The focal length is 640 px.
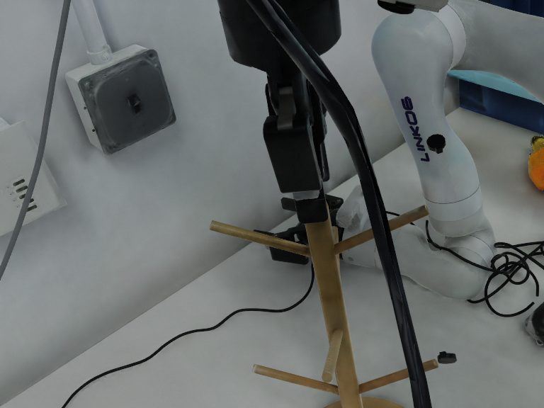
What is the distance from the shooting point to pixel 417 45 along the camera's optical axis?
67.4 centimetres

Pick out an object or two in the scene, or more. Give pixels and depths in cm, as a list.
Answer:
- wooden mug tree (321, 256): 51.6 cm

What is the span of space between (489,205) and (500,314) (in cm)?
24.5

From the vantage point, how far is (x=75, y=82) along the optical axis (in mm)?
750

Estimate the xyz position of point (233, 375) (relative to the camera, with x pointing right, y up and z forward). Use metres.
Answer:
(-0.050, -0.223, 0.833)

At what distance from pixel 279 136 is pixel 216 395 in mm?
520

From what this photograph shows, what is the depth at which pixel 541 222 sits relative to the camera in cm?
96.2

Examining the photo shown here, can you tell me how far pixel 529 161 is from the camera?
103.5cm

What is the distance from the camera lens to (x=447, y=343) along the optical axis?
81.1 cm

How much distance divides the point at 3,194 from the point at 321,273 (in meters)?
0.38

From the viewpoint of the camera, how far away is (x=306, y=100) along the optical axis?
0.41 metres

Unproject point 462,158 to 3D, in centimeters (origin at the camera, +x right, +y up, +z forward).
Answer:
(22.8, 5.5, 76.5)

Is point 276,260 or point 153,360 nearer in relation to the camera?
point 153,360

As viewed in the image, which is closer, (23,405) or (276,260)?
(23,405)

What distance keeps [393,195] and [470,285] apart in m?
0.28

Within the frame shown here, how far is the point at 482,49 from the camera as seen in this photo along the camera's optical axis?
70.5 cm

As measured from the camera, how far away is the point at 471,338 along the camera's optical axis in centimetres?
81.0
